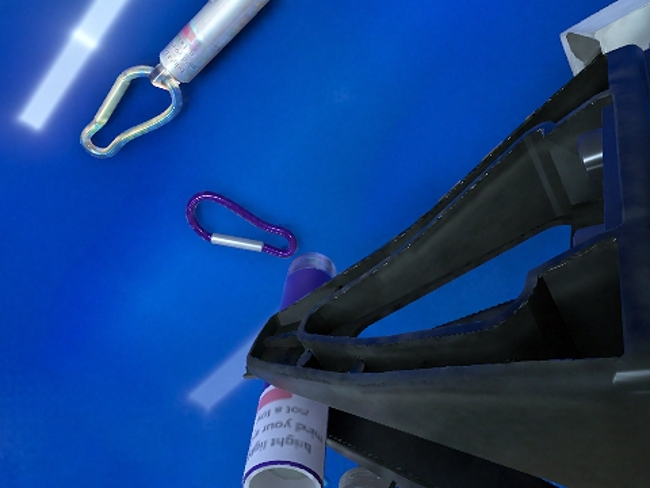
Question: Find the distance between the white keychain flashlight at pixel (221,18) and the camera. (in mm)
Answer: The white keychain flashlight at pixel (221,18) sits about 177 millimetres away.

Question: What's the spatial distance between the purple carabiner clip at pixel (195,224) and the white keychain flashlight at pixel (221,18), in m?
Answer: My estimate is 0.083 metres.

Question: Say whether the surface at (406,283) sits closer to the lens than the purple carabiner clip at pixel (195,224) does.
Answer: yes

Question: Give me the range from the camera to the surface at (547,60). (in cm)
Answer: 18.8 centimetres.

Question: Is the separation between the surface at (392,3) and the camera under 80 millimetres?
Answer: no

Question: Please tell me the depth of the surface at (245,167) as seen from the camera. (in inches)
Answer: 8.5 inches from the camera.

